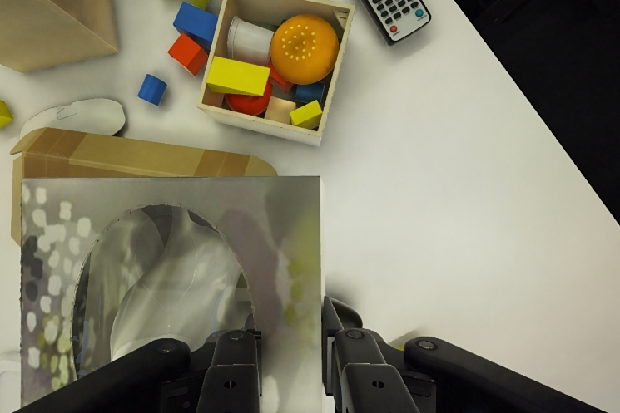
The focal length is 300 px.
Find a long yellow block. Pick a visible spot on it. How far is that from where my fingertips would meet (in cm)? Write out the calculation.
Where the fingertips would meet: at (290, 319), depth ~ 13.6 cm
Long yellow block: at (255, 77), depth ~ 30.5 cm
Forward = object depth - fingertip depth = 30.5 - 13.6 = 16.9 cm
Right of the fingertips ~ -2.8 cm
Down from the fingertips ~ -17.5 cm
Straight-line distance = sqrt(forward**2 + right**2 + down**2) = sqrt(16.9**2 + (-2.8)**2 + (-17.5)**2) = 24.5 cm
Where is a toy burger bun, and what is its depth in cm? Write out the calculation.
Position in the image: (303, 56)
Edges: (279, 74), (329, 25)
Apparent size = sqrt((329 - 279)**2 + (74 - 25)**2) = 70 px
Actual size ~ 7.0 cm
Distance from the camera = focal length * actual size / apparent size = 300 * 7.0 / 70 = 30.0 cm
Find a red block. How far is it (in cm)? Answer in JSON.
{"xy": [180, 49], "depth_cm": 34.8}
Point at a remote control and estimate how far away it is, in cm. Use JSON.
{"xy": [393, 18], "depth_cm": 33.0}
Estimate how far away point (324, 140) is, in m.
0.361
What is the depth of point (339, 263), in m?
0.361
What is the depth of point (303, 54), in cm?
31.0
